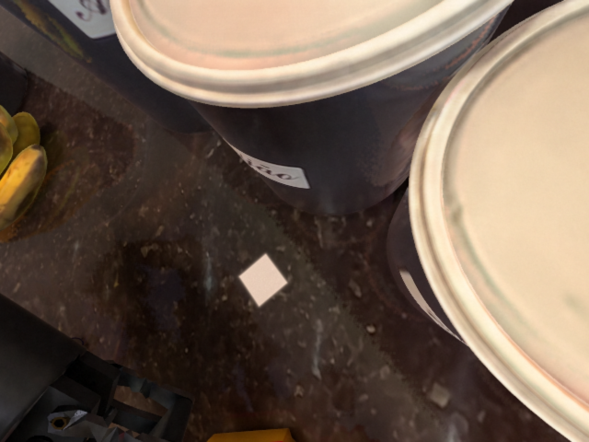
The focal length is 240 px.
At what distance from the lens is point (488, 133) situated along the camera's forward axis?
72mm

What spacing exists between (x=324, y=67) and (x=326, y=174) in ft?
0.21

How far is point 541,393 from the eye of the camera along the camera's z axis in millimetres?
55

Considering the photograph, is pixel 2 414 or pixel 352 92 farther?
pixel 2 414

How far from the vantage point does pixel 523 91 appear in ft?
0.24

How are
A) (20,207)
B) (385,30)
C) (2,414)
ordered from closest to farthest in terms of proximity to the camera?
(385,30) < (2,414) < (20,207)

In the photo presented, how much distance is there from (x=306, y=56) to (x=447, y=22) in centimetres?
3.1

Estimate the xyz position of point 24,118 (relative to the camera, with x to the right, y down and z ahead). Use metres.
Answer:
(-0.337, -0.128, 0.286)

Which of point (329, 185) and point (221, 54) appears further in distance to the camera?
point (329, 185)

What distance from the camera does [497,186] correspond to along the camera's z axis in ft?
0.23

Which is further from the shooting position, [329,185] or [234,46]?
[329,185]

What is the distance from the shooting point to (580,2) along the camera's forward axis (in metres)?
0.07

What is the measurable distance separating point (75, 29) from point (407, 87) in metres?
0.19

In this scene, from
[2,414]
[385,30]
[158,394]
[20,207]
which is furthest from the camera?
[20,207]

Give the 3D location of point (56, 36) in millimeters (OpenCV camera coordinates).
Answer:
(-151, -117, 146)

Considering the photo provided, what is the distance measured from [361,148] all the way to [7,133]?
38.2 centimetres

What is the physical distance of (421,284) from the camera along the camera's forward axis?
9.9 cm

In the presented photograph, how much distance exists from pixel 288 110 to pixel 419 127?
0.06 meters

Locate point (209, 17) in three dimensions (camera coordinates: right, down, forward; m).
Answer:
(-0.027, -0.063, 0.074)

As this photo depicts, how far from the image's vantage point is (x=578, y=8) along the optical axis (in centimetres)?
7.2

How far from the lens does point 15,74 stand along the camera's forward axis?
0.33m

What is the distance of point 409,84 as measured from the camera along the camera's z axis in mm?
70

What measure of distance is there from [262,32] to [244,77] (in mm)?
18
